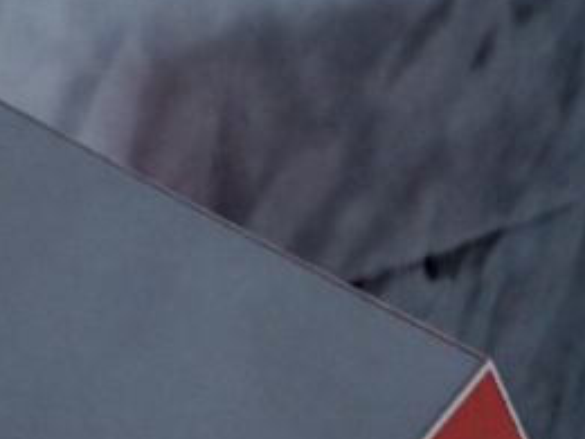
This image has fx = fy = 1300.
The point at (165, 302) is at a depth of 21.9 cm.
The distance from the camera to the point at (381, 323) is 19.9 cm.
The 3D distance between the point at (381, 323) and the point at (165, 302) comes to 4.0 cm.
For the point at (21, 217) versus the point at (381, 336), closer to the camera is the point at (381, 336).
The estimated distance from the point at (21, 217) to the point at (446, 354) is 9.5 cm.
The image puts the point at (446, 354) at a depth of 19.1 cm.
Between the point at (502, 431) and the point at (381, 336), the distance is 2.4 cm.
